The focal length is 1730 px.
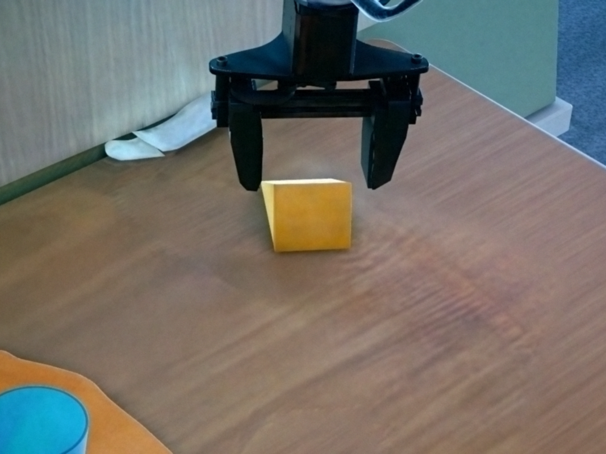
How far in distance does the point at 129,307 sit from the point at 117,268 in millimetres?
29

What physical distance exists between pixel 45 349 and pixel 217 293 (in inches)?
3.39

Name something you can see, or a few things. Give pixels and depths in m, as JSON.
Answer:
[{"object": "yellow cheese wedge", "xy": [292, 225], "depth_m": 0.827}]

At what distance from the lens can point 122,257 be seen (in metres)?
0.823

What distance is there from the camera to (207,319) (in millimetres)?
790

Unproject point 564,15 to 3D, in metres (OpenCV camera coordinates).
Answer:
(0.394, -0.319, 2.600)

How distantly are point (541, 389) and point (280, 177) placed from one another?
0.193 meters

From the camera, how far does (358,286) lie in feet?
2.671

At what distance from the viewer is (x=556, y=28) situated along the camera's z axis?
113.3 centimetres

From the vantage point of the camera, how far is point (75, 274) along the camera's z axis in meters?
0.811

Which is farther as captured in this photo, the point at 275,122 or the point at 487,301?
the point at 275,122

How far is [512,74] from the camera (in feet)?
3.663

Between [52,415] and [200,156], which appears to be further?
[200,156]

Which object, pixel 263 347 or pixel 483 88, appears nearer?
pixel 263 347

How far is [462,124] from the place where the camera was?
36.66 inches

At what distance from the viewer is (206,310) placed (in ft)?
2.607

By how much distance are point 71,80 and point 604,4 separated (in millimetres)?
1882

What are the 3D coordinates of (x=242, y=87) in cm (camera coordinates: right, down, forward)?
(-2.8, -6.4, 79.3)
